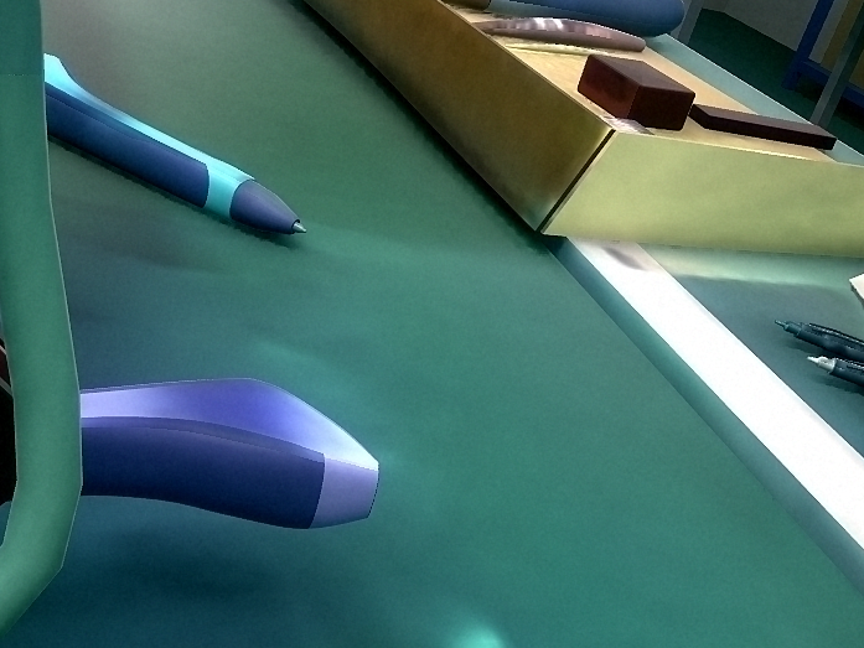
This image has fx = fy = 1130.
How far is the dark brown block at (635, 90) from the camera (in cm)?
71.7
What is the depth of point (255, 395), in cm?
25.9
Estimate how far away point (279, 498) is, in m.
0.250
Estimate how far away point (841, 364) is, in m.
0.440
